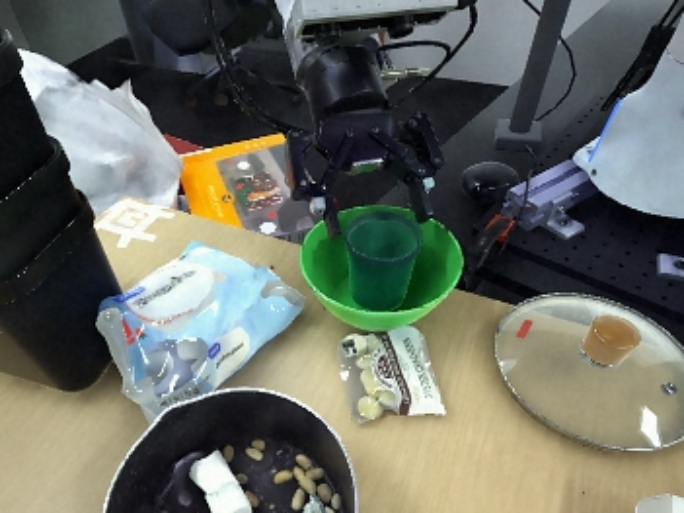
<question>Quick sanity check: the point at [287, 482] more than 65 cm out from the camera?</question>
<answer>no</answer>
<question>How far does the camera sit from the dark green cup near [379, 236]?</question>
<answer>The depth is 49.3 cm.</answer>
<question>If I'm looking through this camera, how far away is the white pot near [168, 498]?</question>
<answer>About 33.5 cm from the camera.</answer>
<question>I'm wondering how far the glass pot lid near [597, 389] is from the blue marshmallow bag near [166, 355].</question>
<answer>The distance is about 36.6 cm.</answer>
<question>Tell me how far it is between the point at [601, 94] and the white pot near [168, 498].</question>
<answer>Roughly 95.9 cm in a straight line.</answer>
<question>Does the blue marshmallow bag near [166, 355] lie farther from the camera than the point at [30, 238]?</question>
<answer>yes</answer>
